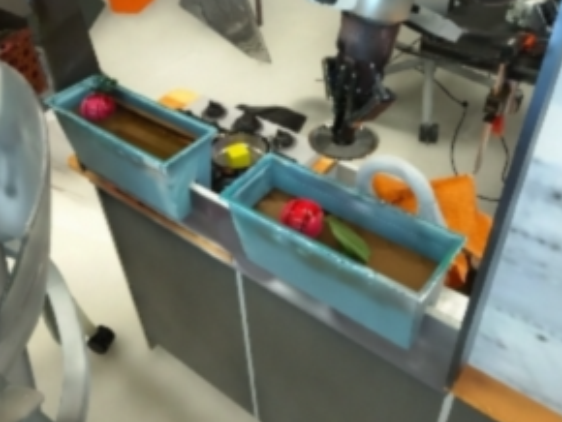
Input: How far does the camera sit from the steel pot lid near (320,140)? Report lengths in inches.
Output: 32.7 inches
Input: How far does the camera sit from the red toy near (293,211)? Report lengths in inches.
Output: 26.1 inches
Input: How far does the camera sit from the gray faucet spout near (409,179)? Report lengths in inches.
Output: 24.5 inches
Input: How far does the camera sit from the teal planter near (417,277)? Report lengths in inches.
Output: 24.7 inches
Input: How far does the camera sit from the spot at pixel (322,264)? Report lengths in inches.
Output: 25.1 inches
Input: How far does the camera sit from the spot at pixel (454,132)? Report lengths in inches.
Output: 77.2 inches
